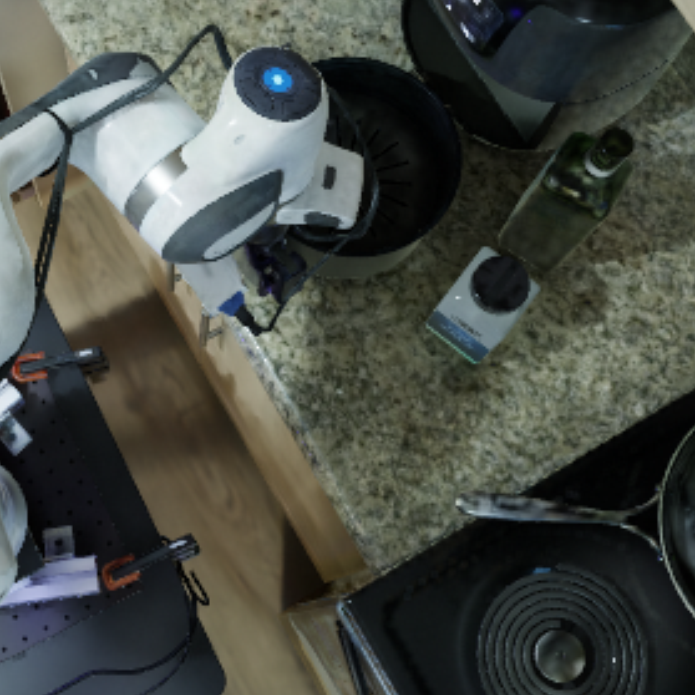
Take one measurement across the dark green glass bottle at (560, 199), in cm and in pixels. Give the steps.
Actual size ≈ 8.1 cm
Edge pixels: (533, 182), (600, 225)
Size in pixels = √((600 − 533)² + (225 − 182)²) = 80 px
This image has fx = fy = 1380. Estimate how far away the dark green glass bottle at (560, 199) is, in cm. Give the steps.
Distance = focal length × actual size / size in pixels = 1380 × 8.1 / 80 = 139.7 cm
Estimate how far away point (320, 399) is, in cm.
150.1
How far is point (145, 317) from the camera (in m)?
2.467
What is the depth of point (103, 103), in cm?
104.3
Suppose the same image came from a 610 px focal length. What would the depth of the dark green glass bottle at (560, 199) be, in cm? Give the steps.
Distance = focal length × actual size / size in pixels = 610 × 8.1 / 80 = 61.8 cm
